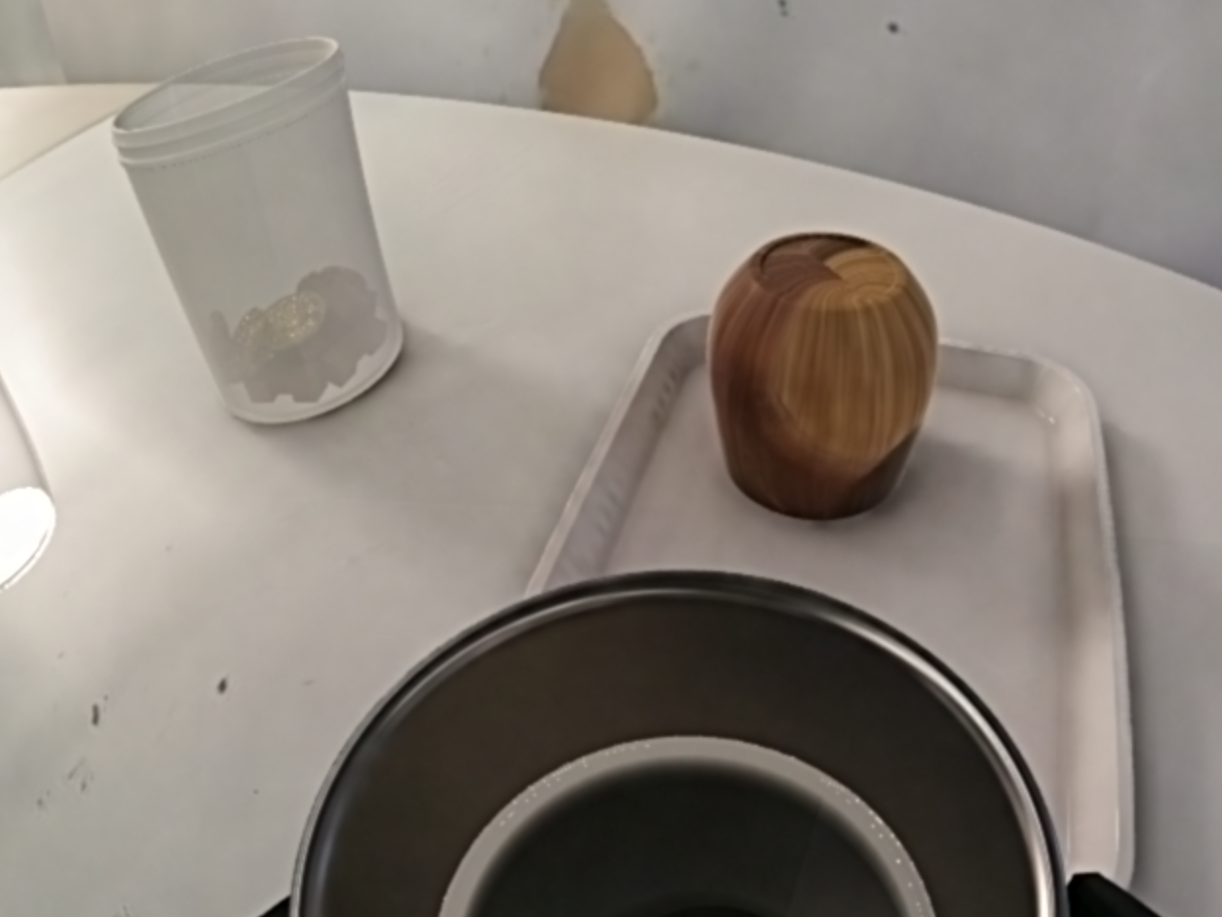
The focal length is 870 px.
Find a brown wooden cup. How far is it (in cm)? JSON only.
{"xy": [861, 352], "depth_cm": 24.2}
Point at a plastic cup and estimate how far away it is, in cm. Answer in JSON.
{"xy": [302, 300], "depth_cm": 30.2}
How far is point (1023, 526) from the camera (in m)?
0.290
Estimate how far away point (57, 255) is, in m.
0.489
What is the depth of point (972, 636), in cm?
25.9
